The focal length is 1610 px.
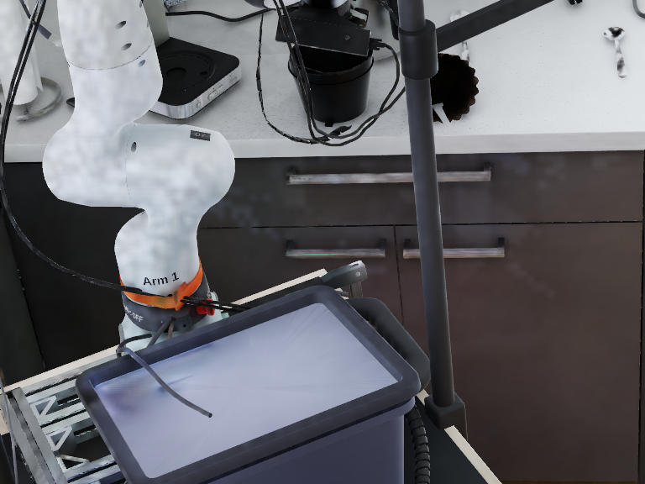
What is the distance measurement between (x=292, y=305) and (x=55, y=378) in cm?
41.3

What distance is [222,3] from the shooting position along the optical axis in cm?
303.1

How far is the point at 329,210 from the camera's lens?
2.744 meters

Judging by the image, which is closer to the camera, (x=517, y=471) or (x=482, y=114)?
(x=482, y=114)

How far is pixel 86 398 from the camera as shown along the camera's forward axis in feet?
6.609

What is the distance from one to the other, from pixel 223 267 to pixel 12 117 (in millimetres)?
450

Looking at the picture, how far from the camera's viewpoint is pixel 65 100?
2.805 metres

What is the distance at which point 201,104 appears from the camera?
2.716 meters

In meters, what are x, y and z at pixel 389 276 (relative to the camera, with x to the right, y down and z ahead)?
(0.117, 0.060, 2.815)

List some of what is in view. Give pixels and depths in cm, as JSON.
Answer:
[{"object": "metal paper towel holder", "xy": [57, 87], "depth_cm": 282.2}, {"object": "metal spoon", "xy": [610, 33], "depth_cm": 279.5}]

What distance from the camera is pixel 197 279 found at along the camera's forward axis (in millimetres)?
2199

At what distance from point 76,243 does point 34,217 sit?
88 millimetres

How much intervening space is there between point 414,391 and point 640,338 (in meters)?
1.100

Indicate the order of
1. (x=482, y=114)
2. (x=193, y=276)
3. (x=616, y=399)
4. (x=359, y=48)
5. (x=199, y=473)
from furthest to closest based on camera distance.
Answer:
(x=616, y=399), (x=482, y=114), (x=359, y=48), (x=193, y=276), (x=199, y=473)

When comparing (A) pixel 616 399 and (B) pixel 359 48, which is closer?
(B) pixel 359 48

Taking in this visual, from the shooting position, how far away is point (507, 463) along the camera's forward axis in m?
3.057

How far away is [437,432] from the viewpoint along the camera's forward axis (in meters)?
2.213

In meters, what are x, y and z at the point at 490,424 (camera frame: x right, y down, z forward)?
(0.314, 0.341, 3.001)
